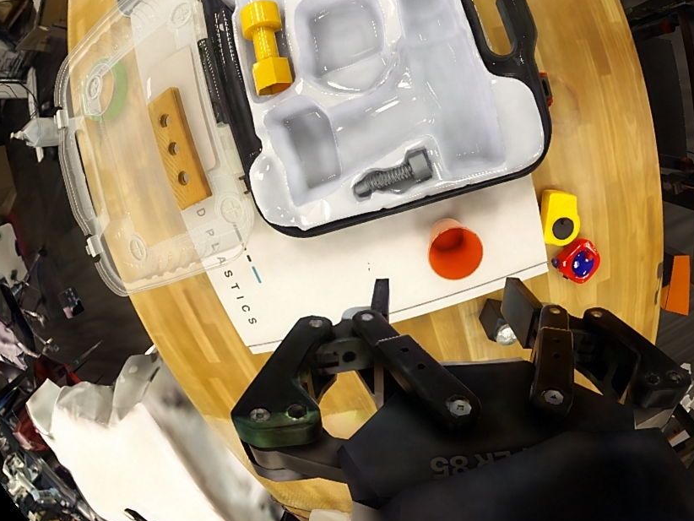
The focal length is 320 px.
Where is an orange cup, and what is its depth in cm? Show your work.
Pixel: (460, 262)
Opposite edges: (429, 239), (480, 265)
Size in the image = √((480 − 429)² + (265 − 239)²) = 57 px
True size ≈ 4.1 cm
Distance from the camera = focal length × true size / size in the image = 320 × 4.1 / 57 = 23.0 cm
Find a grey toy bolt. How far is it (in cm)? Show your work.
Pixel: (419, 170)
Opposite edges: (354, 189), (427, 162)
Size in the image = √((427 − 354)² + (189 − 162)²) = 78 px
True size ≈ 5.2 cm
Distance from the camera = focal length × true size / size in the image = 320 × 5.2 / 78 = 21.3 cm
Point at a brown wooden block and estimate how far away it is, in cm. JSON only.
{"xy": [168, 105], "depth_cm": 23.3}
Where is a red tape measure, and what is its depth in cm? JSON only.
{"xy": [573, 258], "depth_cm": 36.8}
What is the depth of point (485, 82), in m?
0.195
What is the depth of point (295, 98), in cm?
20.5
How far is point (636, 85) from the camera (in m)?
0.326
